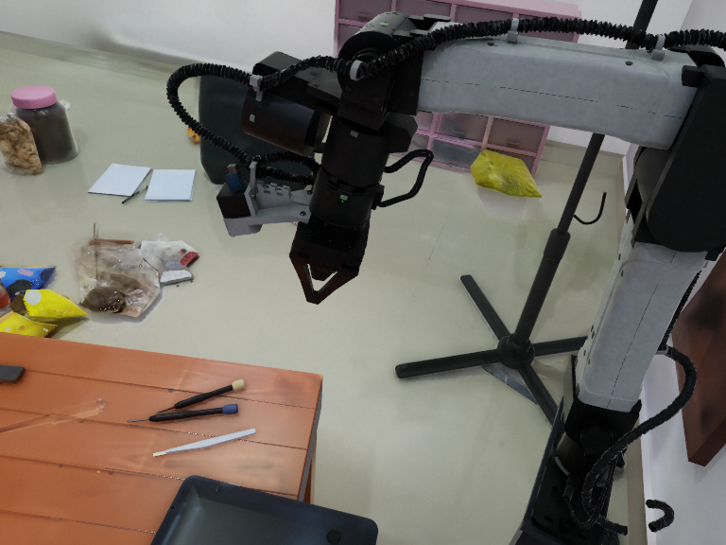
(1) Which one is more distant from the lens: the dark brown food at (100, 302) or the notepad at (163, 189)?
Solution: the notepad
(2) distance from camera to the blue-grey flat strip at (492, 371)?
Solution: approximately 1.332 m
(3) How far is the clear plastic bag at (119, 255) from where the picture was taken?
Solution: approximately 1.538 m
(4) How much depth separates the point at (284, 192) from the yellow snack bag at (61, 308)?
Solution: approximately 0.827 m
